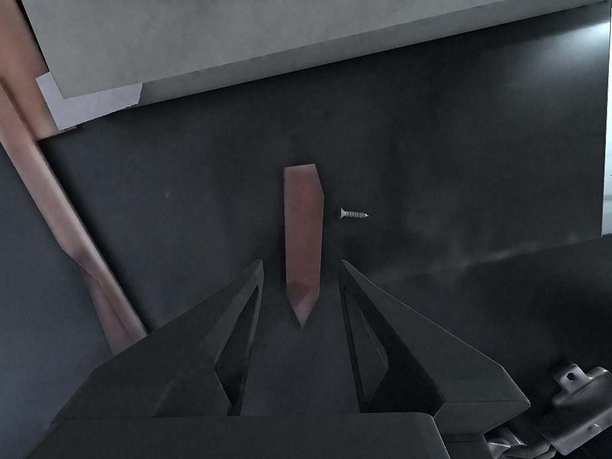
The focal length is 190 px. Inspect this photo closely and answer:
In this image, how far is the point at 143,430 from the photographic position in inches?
1.27

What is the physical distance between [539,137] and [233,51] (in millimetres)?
185

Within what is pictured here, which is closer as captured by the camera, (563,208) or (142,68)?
(142,68)

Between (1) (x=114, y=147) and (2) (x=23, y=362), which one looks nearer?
(1) (x=114, y=147)

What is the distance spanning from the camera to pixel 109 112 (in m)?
0.096

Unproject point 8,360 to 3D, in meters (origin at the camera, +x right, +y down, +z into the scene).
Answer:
(-0.218, 0.096, 0.139)

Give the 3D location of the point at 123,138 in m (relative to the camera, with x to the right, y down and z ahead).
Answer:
(-0.111, -0.055, 0.116)

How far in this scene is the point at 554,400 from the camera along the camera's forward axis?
14.8 centimetres

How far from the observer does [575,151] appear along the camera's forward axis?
12.0cm

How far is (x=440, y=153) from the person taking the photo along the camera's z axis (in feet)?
0.391

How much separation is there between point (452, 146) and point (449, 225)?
0.164 ft

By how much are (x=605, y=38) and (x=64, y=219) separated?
34.0 cm

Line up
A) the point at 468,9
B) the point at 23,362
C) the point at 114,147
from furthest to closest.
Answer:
the point at 23,362 → the point at 114,147 → the point at 468,9

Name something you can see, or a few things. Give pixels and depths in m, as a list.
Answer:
- reddish wooden scrap [303, 178]: 0.118 m

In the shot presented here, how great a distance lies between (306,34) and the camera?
0.093m

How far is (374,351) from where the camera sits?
87 millimetres

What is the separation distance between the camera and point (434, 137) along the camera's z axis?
0.118 m

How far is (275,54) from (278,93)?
19 mm
